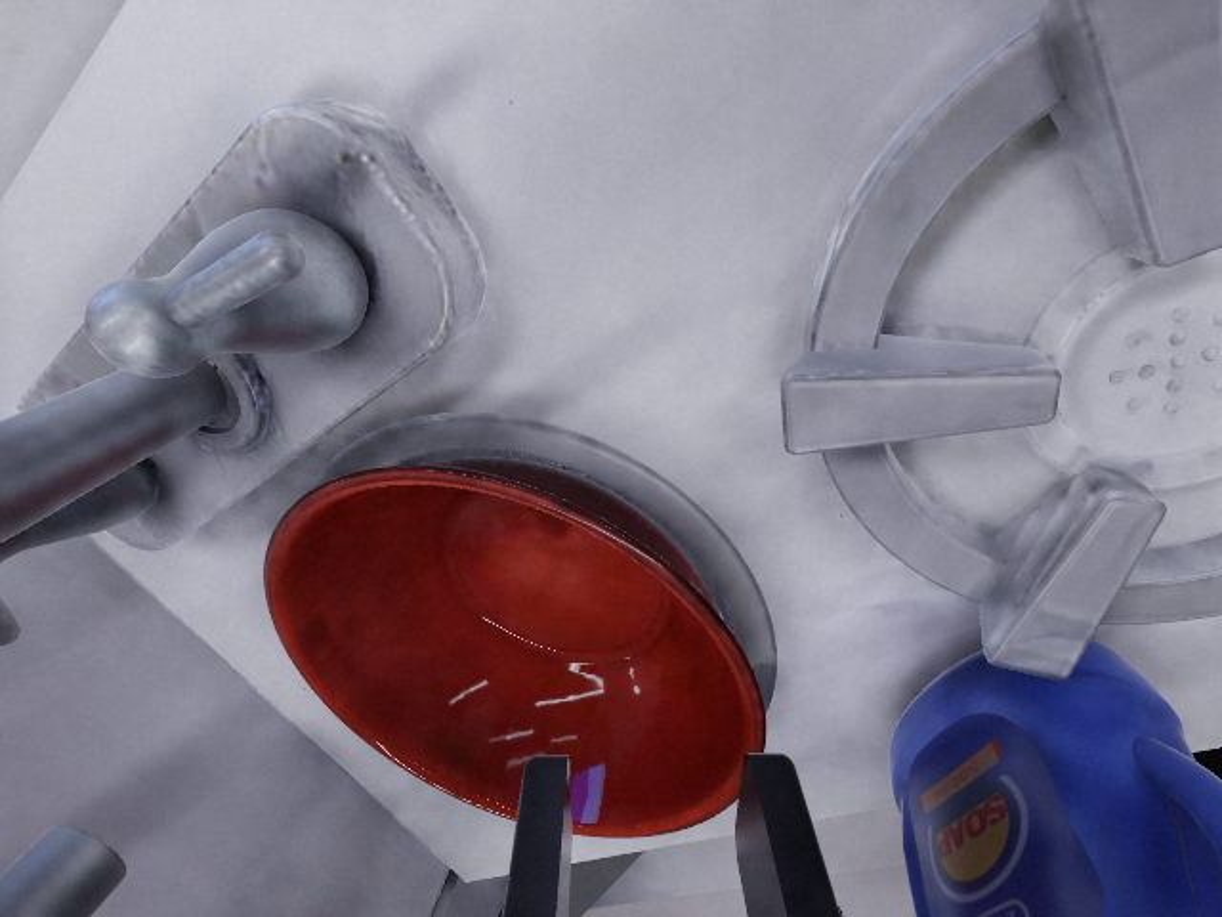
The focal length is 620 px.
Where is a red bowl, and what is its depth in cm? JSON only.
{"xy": [428, 574], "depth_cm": 23.8}
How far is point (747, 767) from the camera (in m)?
0.090
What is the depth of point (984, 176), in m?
0.115
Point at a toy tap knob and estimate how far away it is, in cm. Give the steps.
Pixel: (302, 276)
Edge pixels: (84, 317), (362, 267)
Size in pixels = √((362 - 84)² + (317 - 267)²) = 282 px
True size ≈ 4.9 cm
Distance = focal length · true size / size in pixels = 620 · 4.9 / 282 = 10.8 cm
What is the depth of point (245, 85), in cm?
13.9
